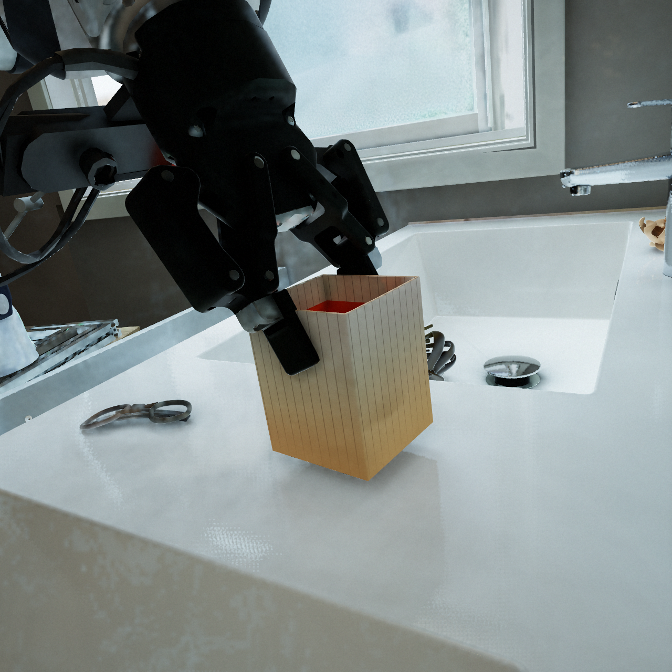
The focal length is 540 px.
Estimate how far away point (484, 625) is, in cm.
18.7
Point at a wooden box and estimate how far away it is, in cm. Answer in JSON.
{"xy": [359, 334], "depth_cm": 23.5}
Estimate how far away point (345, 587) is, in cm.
21.2
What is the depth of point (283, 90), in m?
0.26
